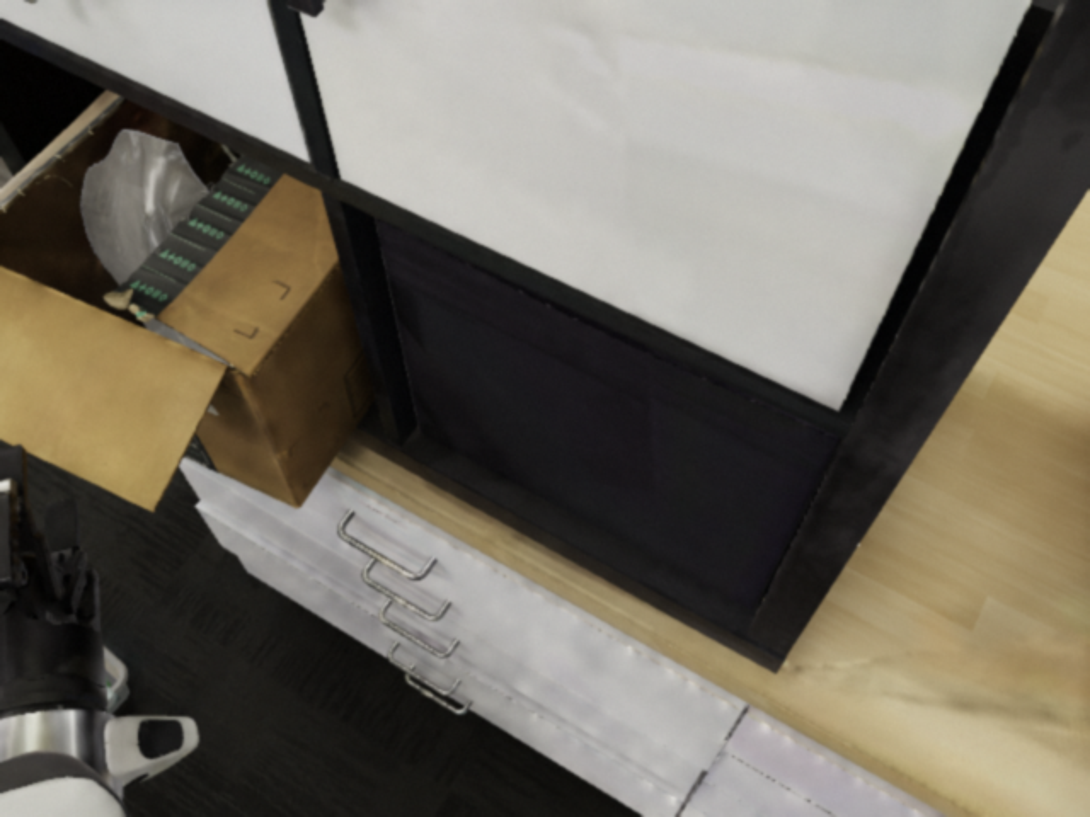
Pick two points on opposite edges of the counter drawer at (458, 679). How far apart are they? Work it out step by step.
Actual span ≈ 75.2 cm
Opposite edges: (211, 530), (677, 812)
Apparent span = √((677 - 211)² + (812 - 530)²) = 545 px
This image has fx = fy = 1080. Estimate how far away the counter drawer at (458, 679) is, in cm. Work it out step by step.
Depth = focal length · actual span / apparent span = 1080 · 75.2 / 545 = 149.0 cm
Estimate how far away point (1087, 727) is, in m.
0.890
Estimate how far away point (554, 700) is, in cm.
130.1
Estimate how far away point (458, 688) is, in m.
1.494
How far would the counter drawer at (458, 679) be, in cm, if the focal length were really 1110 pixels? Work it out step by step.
Depth = focal length · actual span / apparent span = 1110 · 75.2 / 545 = 153.2 cm
